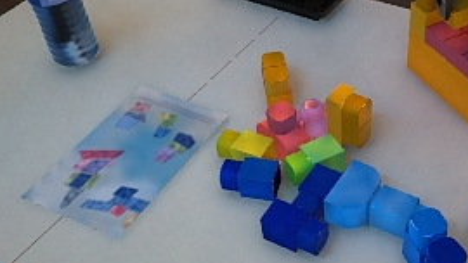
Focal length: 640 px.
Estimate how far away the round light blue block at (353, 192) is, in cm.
65.0
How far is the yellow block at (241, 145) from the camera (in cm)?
70.6
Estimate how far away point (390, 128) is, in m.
0.727
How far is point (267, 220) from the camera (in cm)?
60.8
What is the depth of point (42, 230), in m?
0.667
